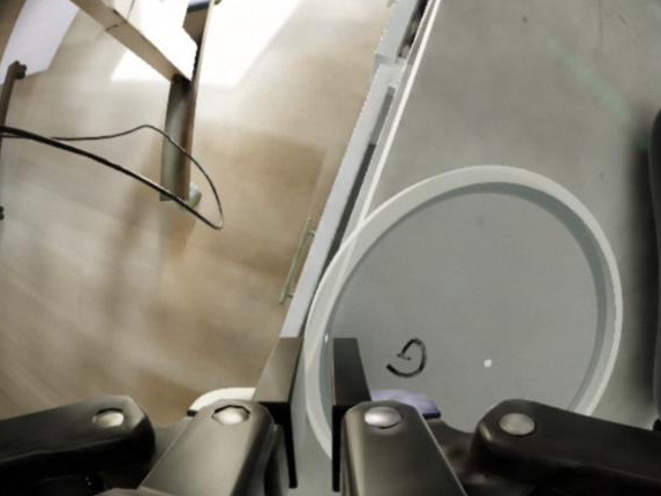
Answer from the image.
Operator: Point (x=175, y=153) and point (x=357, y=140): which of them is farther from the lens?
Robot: point (x=175, y=153)
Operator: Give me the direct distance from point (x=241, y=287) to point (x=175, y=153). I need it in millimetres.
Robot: 346 millimeters
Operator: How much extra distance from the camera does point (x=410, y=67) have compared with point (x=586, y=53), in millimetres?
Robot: 194 millimeters
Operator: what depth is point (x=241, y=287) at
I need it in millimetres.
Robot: 706 millimeters
